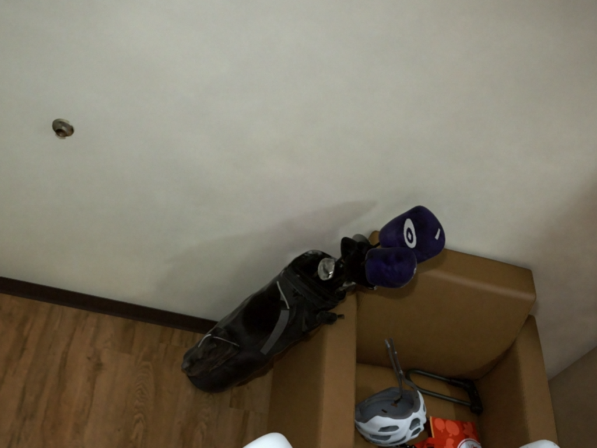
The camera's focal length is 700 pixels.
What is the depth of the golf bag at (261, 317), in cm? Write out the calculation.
True size ≈ 21.7 cm
Opposite edges: (248, 296), (283, 350)
Size in the image = √((283 − 248)² + (350 − 296)²) = 64 px
Depth = focal length × true size ÷ size in the image = 700 × 21.7 ÷ 64 = 237.3 cm
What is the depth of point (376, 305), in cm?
219.5
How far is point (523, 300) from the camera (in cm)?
223.2
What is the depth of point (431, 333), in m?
2.256
